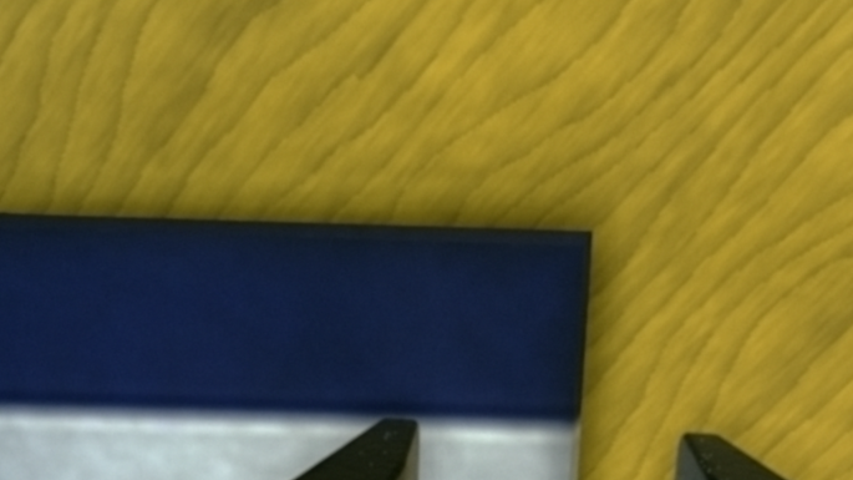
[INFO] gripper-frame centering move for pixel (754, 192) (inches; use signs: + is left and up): (-1.0, 1.1)
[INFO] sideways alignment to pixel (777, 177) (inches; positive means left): -1.1
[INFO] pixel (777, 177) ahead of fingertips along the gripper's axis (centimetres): 1.9
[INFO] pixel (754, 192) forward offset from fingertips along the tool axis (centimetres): 1.9
